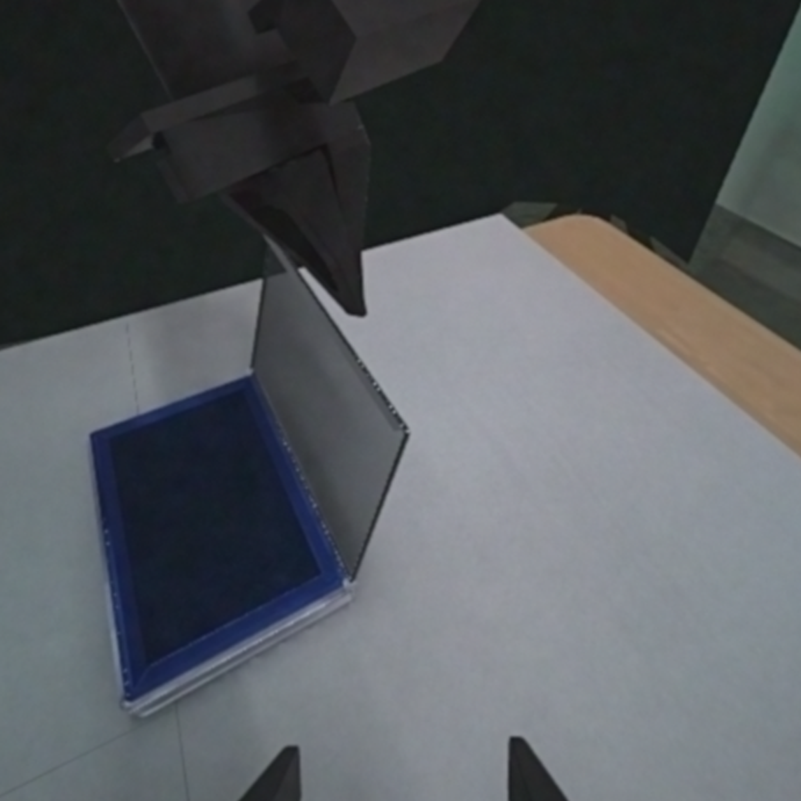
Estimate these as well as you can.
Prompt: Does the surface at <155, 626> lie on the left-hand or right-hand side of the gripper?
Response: left

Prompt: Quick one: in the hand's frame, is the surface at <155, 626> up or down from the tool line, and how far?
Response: down by 1.2 inches

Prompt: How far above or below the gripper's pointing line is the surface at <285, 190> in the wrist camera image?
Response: up by 5.1 inches

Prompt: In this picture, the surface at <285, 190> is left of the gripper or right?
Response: left

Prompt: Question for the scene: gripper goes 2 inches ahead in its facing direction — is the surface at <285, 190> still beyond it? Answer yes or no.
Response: yes

